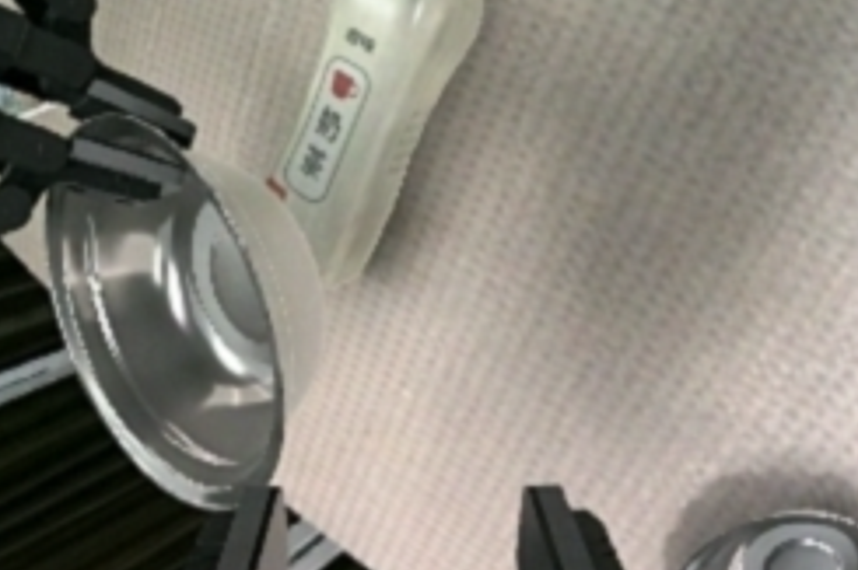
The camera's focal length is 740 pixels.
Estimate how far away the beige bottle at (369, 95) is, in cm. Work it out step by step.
Actual span ≈ 6.1 cm
Edge pixels: (311, 68), (424, 122)
Span in the image = √((424 - 311)² + (122 - 68)²) = 125 px
Depth = focal length × actual span / span in the image = 740 × 6.1 / 125 = 36.1 cm
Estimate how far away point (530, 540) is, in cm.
12.7
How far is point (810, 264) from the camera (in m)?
0.290
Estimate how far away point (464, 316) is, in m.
0.394
